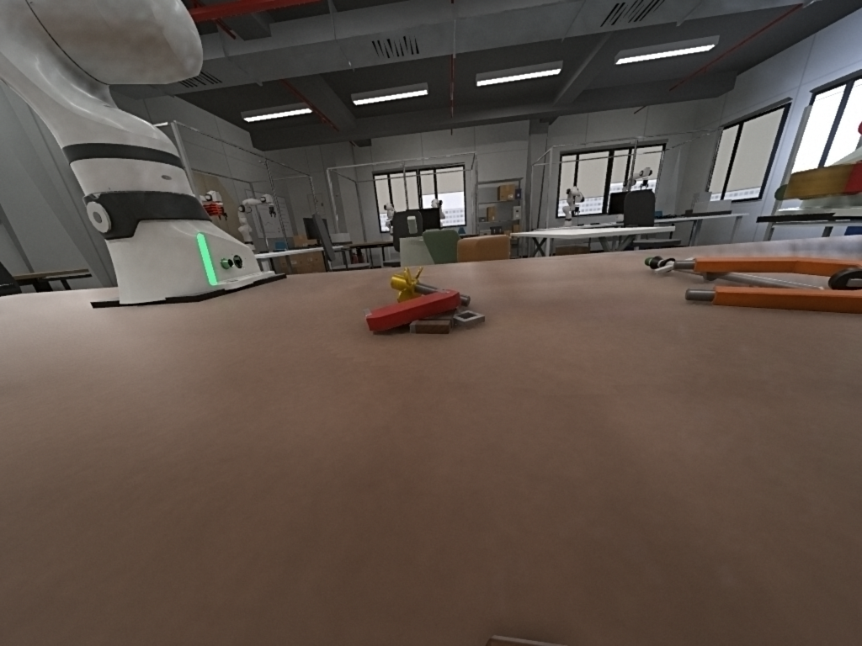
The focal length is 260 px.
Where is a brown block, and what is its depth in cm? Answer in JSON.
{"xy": [443, 320], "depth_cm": 18.1}
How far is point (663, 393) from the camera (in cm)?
10.0
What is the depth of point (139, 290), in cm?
35.8
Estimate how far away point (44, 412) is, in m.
0.121
